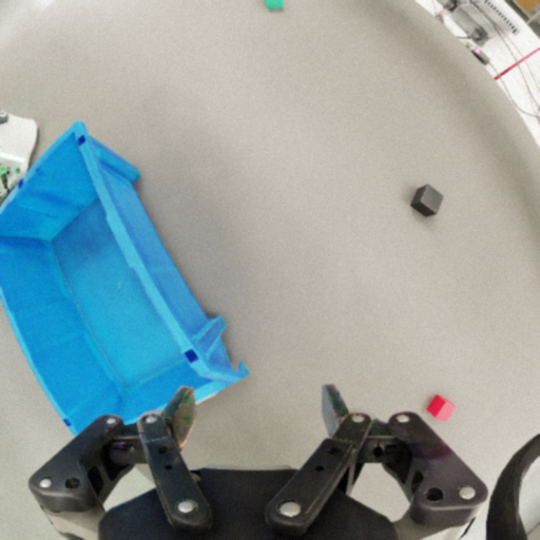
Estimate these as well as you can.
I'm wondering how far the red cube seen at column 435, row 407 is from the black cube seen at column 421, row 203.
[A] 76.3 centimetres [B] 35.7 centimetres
[B]
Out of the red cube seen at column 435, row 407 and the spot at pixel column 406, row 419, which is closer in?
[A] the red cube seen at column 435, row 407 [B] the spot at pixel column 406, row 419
[B]
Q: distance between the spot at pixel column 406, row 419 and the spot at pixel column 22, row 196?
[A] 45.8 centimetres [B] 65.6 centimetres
[A]
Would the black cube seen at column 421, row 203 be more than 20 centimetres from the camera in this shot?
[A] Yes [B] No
[A]
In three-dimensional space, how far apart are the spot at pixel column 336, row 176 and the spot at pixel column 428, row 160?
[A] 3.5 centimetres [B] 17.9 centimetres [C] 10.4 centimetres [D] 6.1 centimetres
[B]
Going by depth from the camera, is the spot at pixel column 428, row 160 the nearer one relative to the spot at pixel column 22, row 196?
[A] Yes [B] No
[B]
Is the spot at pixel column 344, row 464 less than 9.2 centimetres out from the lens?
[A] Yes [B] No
[A]
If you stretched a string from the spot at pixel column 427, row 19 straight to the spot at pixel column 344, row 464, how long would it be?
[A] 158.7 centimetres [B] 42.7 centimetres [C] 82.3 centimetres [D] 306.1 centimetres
[C]
